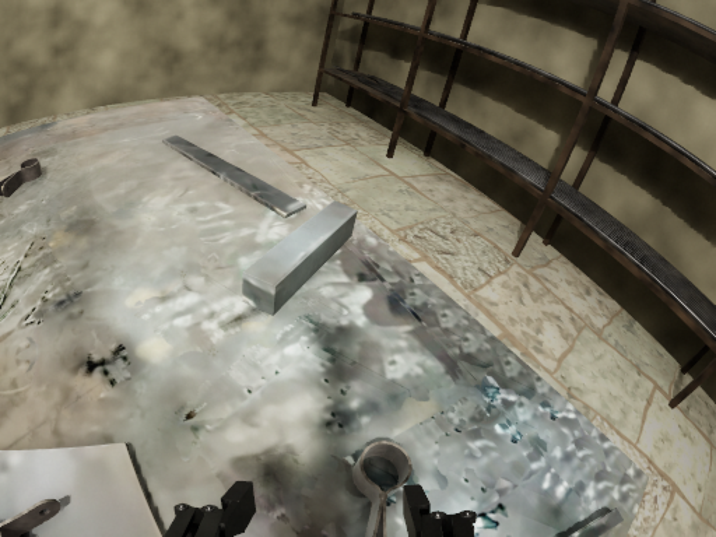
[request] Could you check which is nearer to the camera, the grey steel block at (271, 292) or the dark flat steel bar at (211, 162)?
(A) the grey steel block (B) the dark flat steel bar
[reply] (A) the grey steel block
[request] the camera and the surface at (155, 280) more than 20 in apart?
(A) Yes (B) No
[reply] (B) No
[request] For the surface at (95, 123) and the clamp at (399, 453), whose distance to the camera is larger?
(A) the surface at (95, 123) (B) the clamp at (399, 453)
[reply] (A) the surface at (95, 123)
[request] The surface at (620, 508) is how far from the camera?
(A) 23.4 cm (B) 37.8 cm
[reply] (A) 23.4 cm
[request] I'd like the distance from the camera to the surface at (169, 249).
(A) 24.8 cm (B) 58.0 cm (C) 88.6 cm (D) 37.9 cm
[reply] (D) 37.9 cm
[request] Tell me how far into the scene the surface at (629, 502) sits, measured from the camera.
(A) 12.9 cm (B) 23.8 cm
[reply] (B) 23.8 cm
